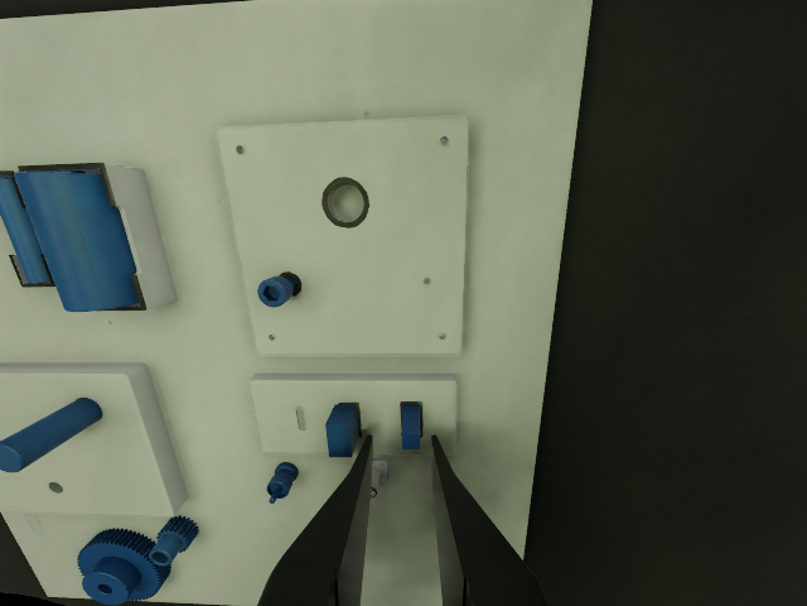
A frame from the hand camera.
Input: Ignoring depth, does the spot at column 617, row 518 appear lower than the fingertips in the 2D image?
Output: yes
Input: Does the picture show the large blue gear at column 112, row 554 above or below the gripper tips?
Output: below
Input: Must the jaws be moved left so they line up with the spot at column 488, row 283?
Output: no
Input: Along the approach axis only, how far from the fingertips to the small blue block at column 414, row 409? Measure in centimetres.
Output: 0.6
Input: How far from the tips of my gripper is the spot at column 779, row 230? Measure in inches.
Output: 8.5
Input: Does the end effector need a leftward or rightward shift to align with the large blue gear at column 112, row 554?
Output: left
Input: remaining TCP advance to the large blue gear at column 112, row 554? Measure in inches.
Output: 1.4
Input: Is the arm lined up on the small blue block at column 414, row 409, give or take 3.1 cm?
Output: yes
